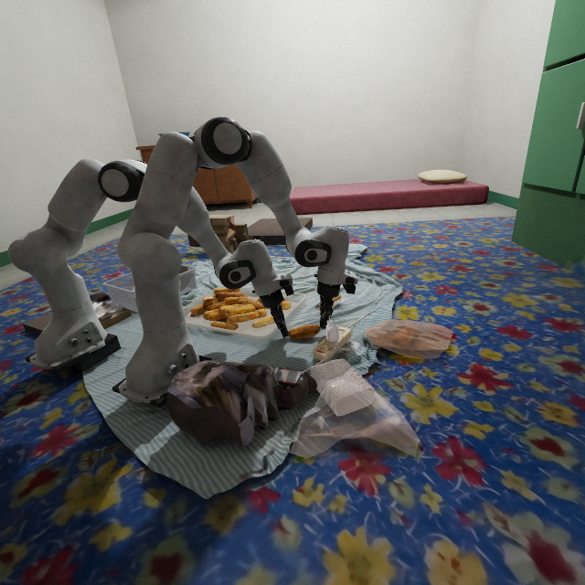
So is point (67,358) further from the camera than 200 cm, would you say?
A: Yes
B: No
B

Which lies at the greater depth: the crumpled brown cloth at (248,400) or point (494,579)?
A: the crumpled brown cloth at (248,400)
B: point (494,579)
A

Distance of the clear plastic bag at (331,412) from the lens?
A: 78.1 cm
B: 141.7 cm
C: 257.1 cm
A

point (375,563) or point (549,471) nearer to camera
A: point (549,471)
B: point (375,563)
B

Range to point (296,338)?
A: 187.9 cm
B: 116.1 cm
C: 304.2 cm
B

